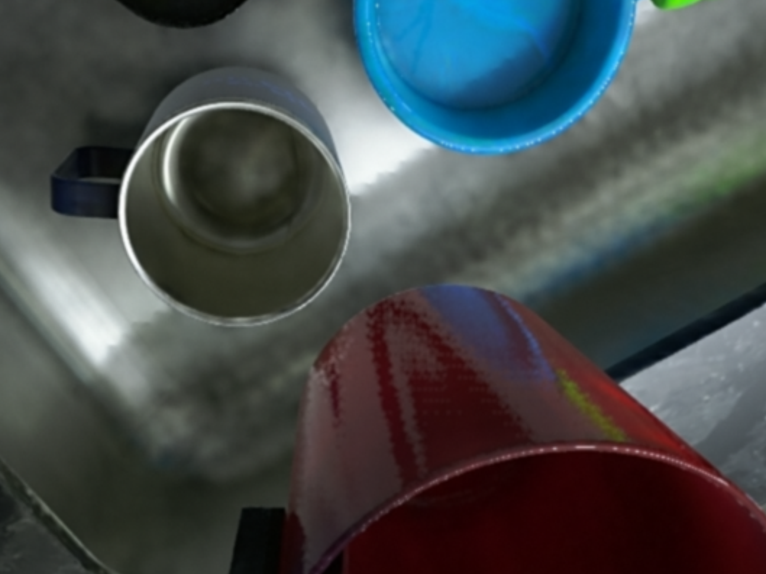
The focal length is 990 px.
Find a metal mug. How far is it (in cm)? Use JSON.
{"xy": [245, 228], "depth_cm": 46.8}
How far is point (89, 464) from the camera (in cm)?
45.9
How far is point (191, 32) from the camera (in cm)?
44.3
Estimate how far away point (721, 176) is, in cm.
47.9
